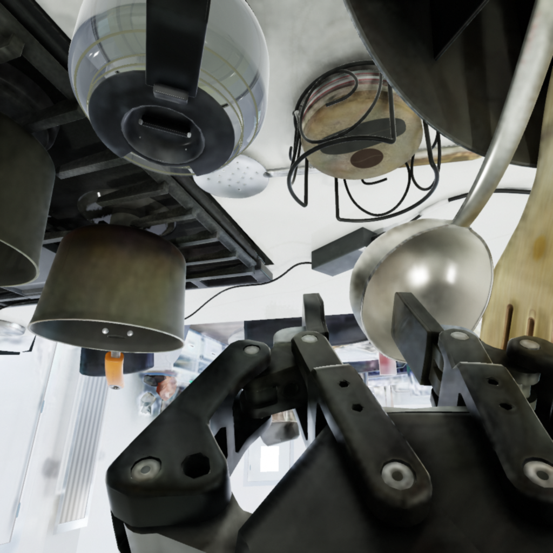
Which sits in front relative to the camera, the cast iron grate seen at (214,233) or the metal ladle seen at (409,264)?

The metal ladle

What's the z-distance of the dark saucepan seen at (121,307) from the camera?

43.9 cm

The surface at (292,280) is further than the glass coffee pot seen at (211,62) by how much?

53.0 cm

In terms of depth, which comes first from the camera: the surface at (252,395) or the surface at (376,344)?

The surface at (252,395)

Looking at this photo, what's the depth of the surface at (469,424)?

8.9 cm

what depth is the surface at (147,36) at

18.4 cm

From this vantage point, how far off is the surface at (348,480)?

7.6 cm

